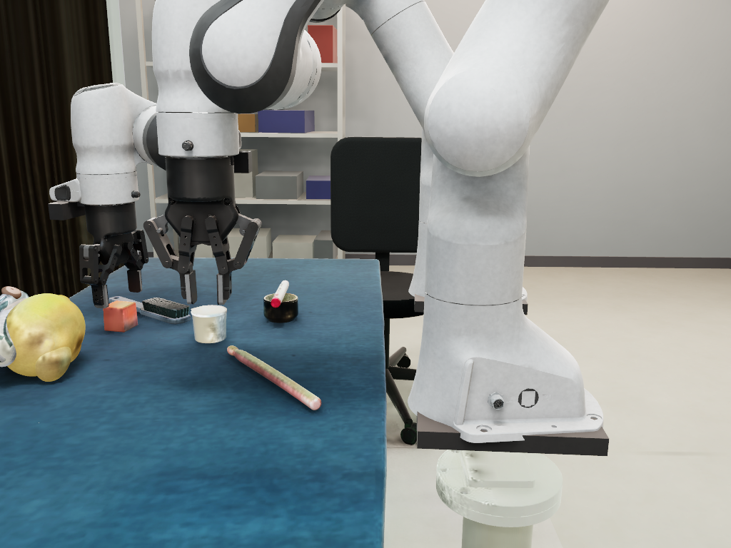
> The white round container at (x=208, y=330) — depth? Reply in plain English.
In camera coordinates, the white round container at (x=208, y=330) has a depth of 101.5 centimeters.
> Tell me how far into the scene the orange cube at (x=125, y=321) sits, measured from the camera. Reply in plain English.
Looking through the camera, the orange cube at (x=125, y=321) is about 107.0 centimeters away.
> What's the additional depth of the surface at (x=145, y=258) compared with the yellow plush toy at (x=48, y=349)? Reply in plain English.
In this image, the surface at (x=145, y=258) is behind the yellow plush toy at (x=48, y=349) by roughly 26.9 centimeters.
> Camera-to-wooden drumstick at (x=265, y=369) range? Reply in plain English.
The wooden drumstick at (x=265, y=369) has a depth from the camera of 88.5 centimeters.
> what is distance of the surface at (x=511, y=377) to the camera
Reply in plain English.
The surface at (x=511, y=377) lies at roughly 71.2 centimeters from the camera.
